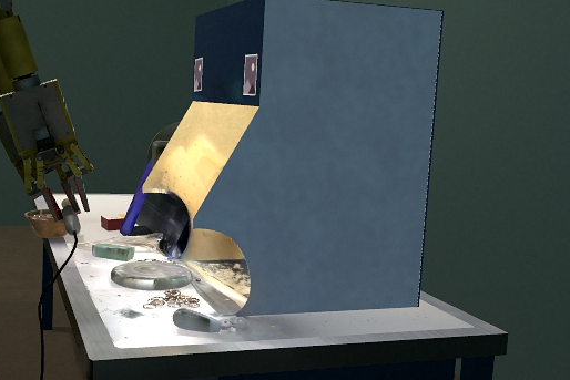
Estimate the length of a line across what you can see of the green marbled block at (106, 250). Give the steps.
Real size ≈ 7.6 cm
Edges: (92, 249), (134, 254)
Size in the image = √((134 − 92)² + (254 − 249)²) = 42 px
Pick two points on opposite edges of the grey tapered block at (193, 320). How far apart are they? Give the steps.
Real size ≈ 6.2 cm
Edges: (173, 316), (220, 327)
Size in the image = √((220 − 173)² + (327 − 316)²) = 48 px
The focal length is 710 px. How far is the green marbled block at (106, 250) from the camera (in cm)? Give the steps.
Depth = focal length × real size ÷ size in the image = 710 × 7.6 ÷ 42 = 128.5 cm
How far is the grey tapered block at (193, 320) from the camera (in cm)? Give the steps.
Depth = focal length × real size ÷ size in the image = 710 × 6.2 ÷ 48 = 91.7 cm
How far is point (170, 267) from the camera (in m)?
1.151
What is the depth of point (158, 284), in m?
1.071
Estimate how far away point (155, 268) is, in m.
1.142
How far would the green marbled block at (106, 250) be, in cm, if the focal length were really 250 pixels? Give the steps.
Depth = focal length × real size ÷ size in the image = 250 × 7.6 ÷ 42 = 45.2 cm
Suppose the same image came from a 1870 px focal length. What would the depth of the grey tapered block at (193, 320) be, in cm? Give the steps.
Depth = focal length × real size ÷ size in the image = 1870 × 6.2 ÷ 48 = 241.5 cm
